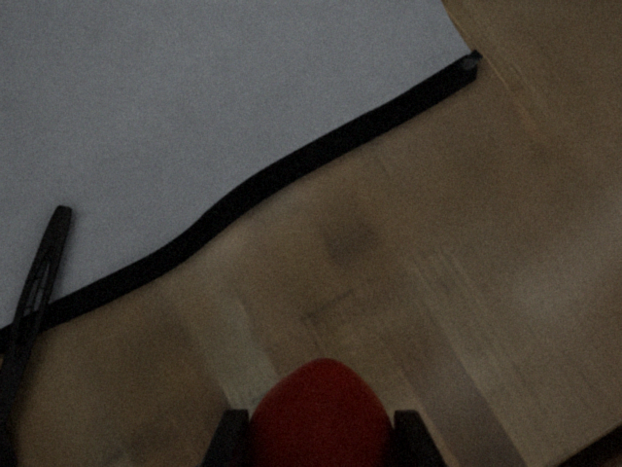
The distance between the camera and the surface at <386, 59> comes out to 25cm.
The z-distance from the camera to the surface at <492, 404> is 22cm.
From where the picture was taken, the surface at <588, 146> is about 24cm away.
